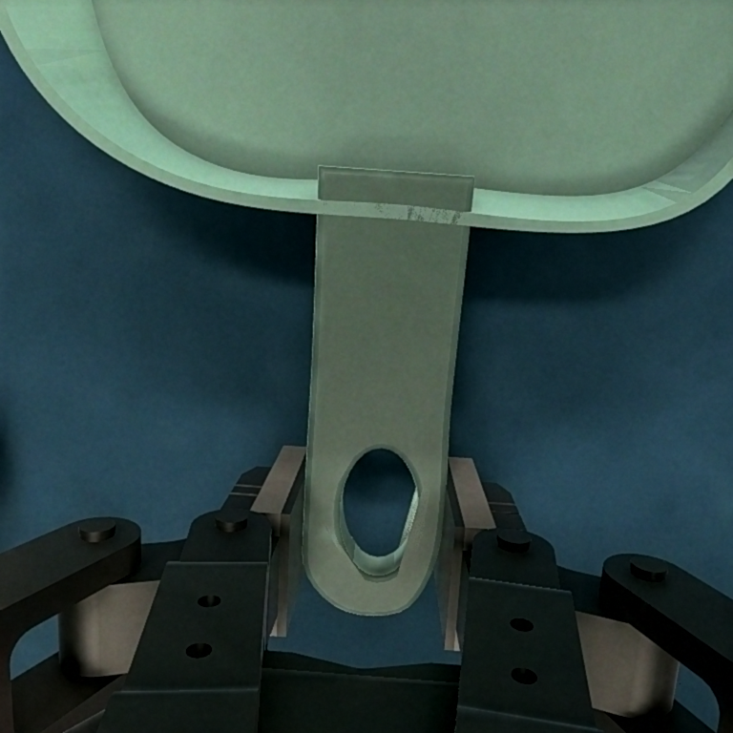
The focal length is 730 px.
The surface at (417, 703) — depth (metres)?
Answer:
That's 0.074 m.
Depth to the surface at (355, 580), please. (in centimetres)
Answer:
Looks like 13.7 cm.
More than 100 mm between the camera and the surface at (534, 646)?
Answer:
no
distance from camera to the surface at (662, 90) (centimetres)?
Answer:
Approximately 13.1 cm.
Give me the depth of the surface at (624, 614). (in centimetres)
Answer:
Maybe 9.8 cm.
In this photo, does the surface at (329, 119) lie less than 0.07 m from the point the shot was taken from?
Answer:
no
